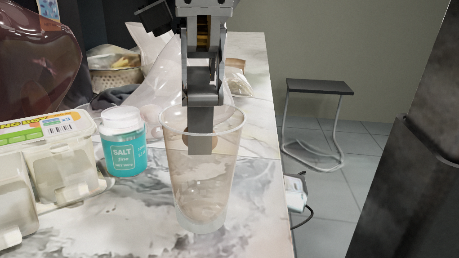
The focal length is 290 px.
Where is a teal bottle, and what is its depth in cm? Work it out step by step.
Pixel: (130, 159)
Endpoints: (103, 150), (146, 146)
Apparent size = √((146 − 103)² + (150 − 146)²) = 43 px
Actual size ≈ 6.0 cm
Distance from the camera = focal length × actual size / apparent size = 290 × 6.0 / 43 = 40.5 cm
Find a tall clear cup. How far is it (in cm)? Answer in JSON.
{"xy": [195, 193], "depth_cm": 28.3}
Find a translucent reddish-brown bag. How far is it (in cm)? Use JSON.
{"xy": [29, 76], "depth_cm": 46.4}
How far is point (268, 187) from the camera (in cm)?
39.2
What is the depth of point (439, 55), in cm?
31.6
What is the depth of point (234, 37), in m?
1.599
